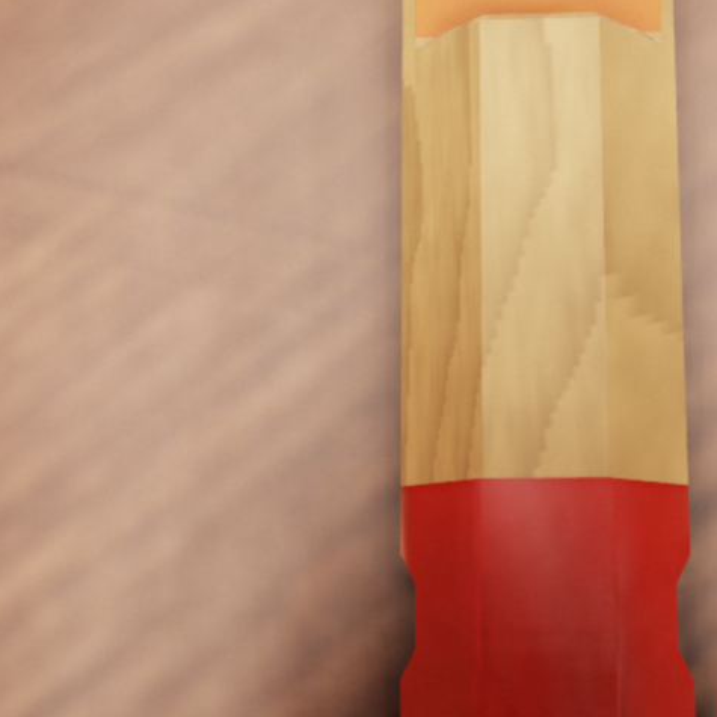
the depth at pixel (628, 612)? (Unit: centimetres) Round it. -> Around 9 centimetres.
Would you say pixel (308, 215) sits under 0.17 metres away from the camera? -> Yes.
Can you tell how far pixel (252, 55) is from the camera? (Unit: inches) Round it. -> Around 5 inches.
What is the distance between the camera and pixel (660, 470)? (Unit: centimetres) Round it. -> Around 9 centimetres.
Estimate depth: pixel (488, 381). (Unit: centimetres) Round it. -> Around 9 centimetres.
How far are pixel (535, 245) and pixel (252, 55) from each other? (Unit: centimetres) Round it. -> Around 4 centimetres.
